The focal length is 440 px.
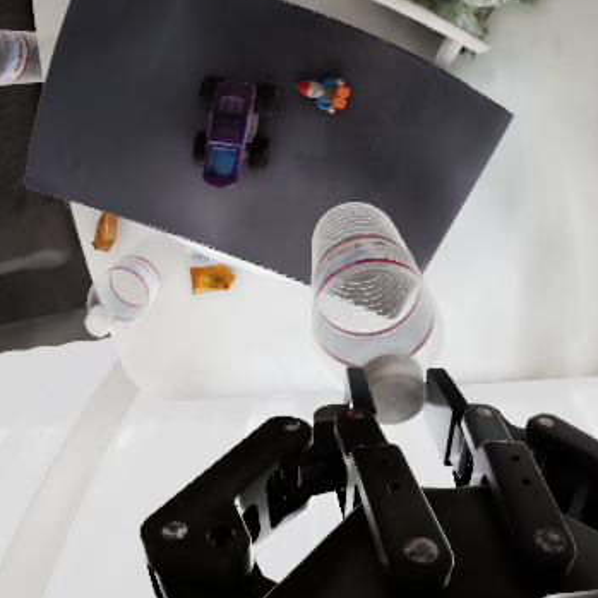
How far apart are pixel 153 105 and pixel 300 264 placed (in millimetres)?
173

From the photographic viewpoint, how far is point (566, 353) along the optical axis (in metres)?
0.595

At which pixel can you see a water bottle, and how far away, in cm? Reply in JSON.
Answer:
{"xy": [355, 326], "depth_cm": 17.7}

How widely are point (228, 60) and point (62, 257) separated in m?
0.853

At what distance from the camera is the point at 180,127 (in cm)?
30.8

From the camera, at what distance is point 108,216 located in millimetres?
528

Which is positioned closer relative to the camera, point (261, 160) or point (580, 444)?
point (580, 444)

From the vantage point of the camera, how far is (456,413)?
127mm

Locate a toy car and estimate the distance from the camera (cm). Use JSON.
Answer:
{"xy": [223, 158], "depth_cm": 27.5}

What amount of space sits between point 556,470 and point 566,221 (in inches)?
20.18

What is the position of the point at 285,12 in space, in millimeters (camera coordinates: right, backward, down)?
(-11, -269, -206)

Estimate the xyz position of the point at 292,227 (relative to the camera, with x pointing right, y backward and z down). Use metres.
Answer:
(-0.005, -0.339, -0.056)

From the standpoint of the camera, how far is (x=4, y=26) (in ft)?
2.326

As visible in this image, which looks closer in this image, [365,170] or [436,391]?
[436,391]

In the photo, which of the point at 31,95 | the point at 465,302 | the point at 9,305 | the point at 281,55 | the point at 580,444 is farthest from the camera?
the point at 9,305

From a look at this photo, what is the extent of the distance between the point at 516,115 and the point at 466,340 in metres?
0.321

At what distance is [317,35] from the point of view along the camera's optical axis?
0.902ft

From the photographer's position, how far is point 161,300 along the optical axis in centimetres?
60.3

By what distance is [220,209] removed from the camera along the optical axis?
1.100 ft
